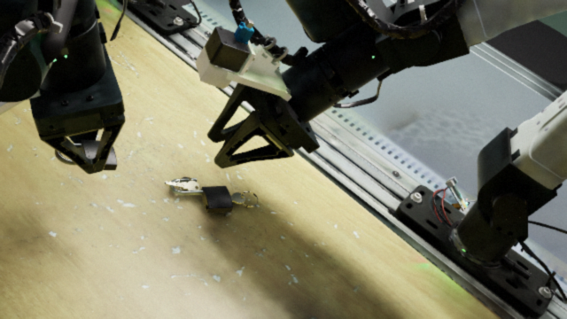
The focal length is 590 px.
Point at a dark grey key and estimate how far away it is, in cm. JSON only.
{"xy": [190, 186], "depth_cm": 65.3}
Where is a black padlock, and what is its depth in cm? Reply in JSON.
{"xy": [210, 197], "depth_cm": 63.9}
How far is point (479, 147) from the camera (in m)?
0.881
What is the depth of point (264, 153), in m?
0.614
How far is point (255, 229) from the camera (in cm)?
64.2
